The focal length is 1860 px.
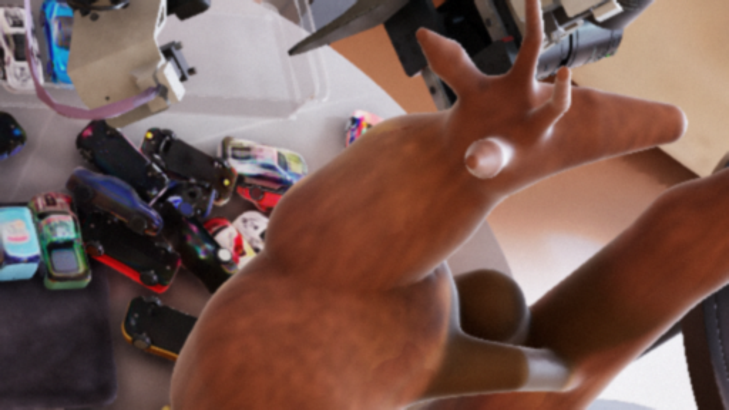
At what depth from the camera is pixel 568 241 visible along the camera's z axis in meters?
1.945

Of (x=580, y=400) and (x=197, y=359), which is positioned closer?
(x=197, y=359)

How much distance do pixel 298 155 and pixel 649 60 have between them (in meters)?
0.730

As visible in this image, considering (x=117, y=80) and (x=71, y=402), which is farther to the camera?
(x=71, y=402)

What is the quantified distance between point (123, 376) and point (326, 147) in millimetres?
259

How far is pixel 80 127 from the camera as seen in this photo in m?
1.256

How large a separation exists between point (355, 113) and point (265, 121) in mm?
69

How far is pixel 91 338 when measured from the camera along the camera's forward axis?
3.836 ft

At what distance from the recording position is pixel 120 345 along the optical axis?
3.882 ft

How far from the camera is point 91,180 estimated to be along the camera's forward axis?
3.954 ft

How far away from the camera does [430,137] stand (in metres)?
0.815

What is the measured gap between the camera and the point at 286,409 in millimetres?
846

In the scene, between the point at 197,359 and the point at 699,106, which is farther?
the point at 699,106

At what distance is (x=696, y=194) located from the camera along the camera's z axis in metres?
0.853

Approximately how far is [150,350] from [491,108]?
45.6 centimetres

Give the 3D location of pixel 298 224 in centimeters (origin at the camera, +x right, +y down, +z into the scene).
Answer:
(-3.0, 0.9, 85.5)

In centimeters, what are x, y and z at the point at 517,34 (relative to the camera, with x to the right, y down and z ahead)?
(9.4, -10.4, 114.0)
